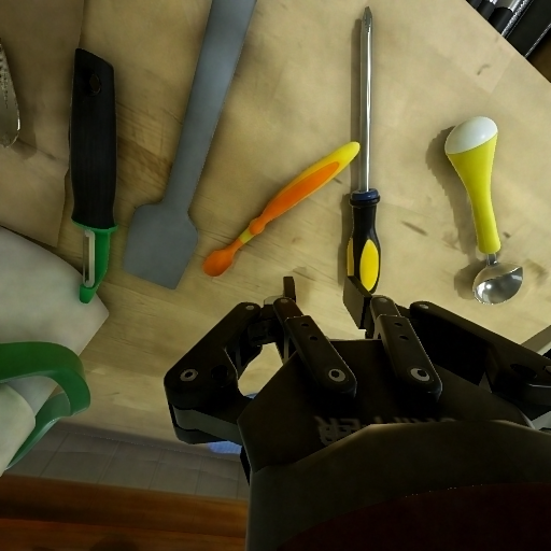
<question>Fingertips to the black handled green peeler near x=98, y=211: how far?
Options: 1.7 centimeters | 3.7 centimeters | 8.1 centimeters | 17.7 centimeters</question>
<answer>17.7 centimeters</answer>
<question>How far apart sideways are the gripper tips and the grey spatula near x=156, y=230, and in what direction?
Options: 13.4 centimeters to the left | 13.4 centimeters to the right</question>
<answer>13.4 centimeters to the left</answer>
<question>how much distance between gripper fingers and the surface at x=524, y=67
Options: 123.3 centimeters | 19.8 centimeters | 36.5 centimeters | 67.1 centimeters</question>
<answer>19.8 centimeters</answer>
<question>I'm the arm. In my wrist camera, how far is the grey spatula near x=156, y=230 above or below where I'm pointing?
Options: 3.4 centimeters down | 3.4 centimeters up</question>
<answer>3.4 centimeters up</answer>
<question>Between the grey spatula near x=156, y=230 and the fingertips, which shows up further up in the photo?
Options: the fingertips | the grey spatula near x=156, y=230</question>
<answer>the grey spatula near x=156, y=230</answer>
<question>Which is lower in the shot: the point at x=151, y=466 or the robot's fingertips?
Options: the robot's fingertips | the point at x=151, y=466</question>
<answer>the point at x=151, y=466</answer>
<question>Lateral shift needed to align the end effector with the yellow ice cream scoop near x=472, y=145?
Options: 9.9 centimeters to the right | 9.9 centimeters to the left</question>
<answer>9.9 centimeters to the right</answer>
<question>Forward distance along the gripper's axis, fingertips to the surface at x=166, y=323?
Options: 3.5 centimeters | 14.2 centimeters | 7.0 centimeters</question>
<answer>7.0 centimeters</answer>
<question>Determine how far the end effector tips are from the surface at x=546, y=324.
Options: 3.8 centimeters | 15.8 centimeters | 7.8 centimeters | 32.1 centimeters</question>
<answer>32.1 centimeters</answer>
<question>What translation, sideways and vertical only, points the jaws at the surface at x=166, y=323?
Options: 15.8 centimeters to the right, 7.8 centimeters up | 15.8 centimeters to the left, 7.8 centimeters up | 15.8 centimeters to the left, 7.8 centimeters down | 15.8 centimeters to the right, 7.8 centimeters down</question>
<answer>15.8 centimeters to the left, 7.8 centimeters down</answer>
